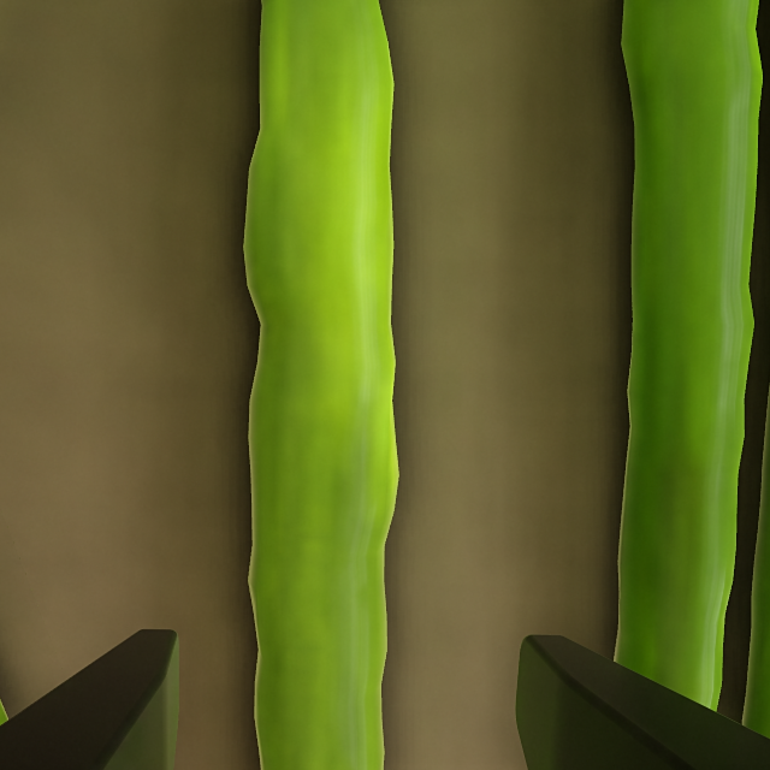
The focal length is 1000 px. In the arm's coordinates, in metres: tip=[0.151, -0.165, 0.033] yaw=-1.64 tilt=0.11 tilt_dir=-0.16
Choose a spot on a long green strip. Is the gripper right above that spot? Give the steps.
Long green strip: pixel (320, 155)
Where the gripper would land: (324, 583)
Gap right in the picture: about -0.003 m
Gap up in the picture: about 0.059 m
Picture right, in the arm's axes = (cos(yaw), sin(yaw)) = (cos(-1.64), sin(-1.64)) = (-0.069, -0.998)
Picture up, in the arm's axes = (-sin(yaw), cos(yaw)) = (0.998, -0.069)
Move = gap right * picture right + gap up * picture up = -0.003 * (-0.069, -0.998) + 0.059 * (0.998, -0.069) = (0.059, -0.001) m
New position = tip + move = (0.151, -0.165) + (0.059, -0.001) = (0.210, -0.166) m
Distance to move = sqrt(0.059^2 + (-0.001)^2) = 0.059 m
Lined up (within 0.02 m)? 0.059 >= 0.02, so no
